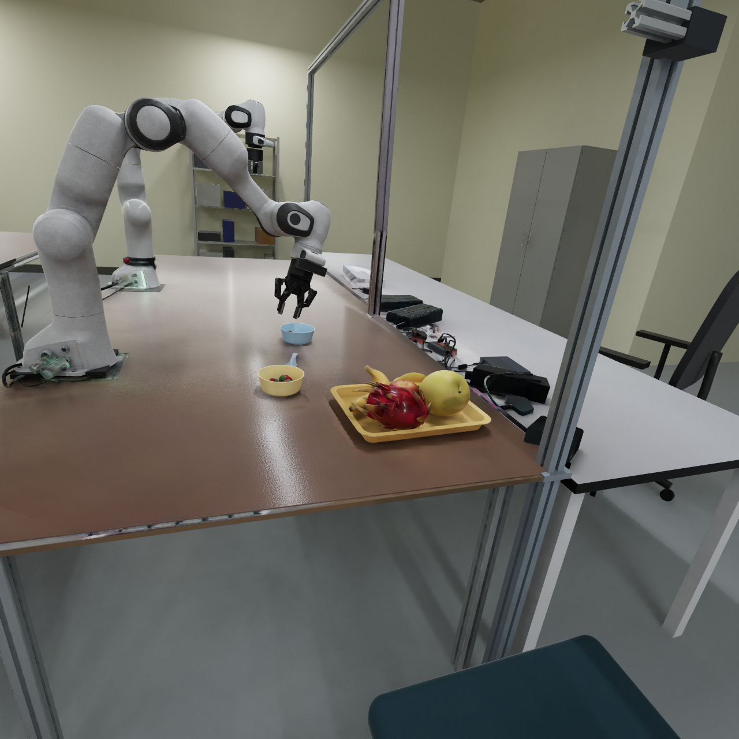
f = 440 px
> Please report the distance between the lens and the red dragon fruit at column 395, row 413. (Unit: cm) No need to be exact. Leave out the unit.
95
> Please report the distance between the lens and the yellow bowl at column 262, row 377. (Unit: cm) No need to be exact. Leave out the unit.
116
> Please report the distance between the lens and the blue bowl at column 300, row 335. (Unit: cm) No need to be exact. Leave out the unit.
148
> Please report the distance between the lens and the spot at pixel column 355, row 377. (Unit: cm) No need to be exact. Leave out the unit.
128
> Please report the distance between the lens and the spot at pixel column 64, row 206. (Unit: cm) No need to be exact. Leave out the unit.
104
